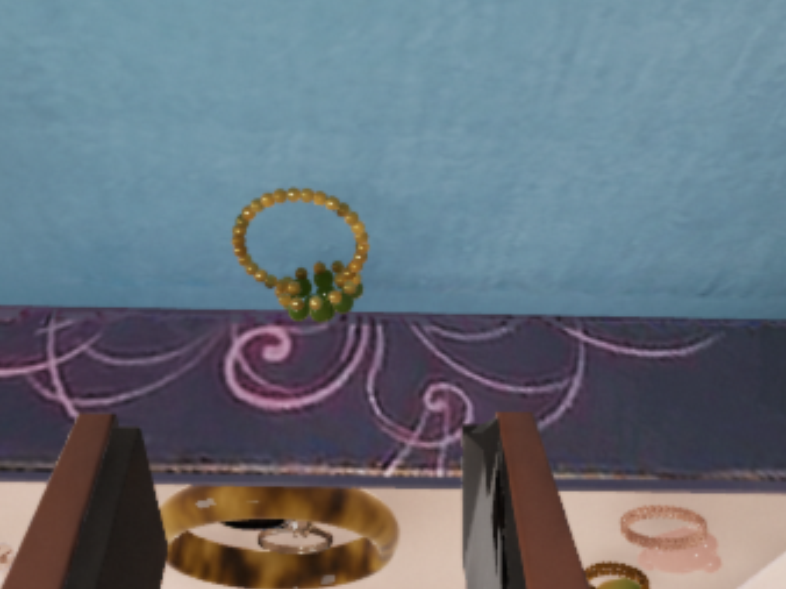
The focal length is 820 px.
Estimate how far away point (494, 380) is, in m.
0.139
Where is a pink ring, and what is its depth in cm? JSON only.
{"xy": [696, 543], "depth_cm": 21.2}
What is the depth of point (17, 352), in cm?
14.0
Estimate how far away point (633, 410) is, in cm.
13.6
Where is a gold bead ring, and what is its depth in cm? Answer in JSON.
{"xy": [294, 301], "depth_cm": 12.9}
